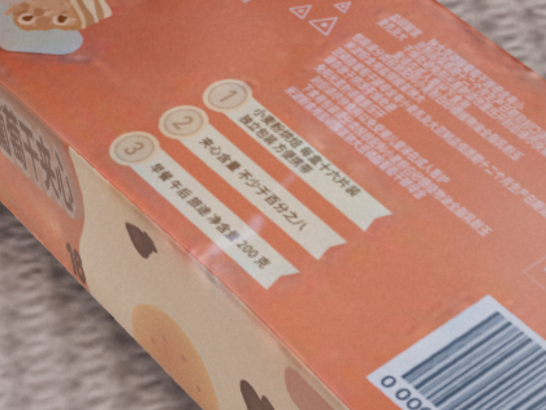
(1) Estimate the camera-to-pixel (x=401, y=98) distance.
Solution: approximately 0.39 metres
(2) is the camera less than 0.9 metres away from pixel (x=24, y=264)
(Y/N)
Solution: Y
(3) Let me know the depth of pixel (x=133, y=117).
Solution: approximately 0.40 metres
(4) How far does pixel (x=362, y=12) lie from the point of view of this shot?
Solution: approximately 0.41 metres
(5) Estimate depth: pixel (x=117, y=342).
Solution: approximately 0.42 metres
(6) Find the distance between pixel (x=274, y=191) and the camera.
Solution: approximately 0.38 metres
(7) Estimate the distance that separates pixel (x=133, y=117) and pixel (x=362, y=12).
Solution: approximately 0.06 metres
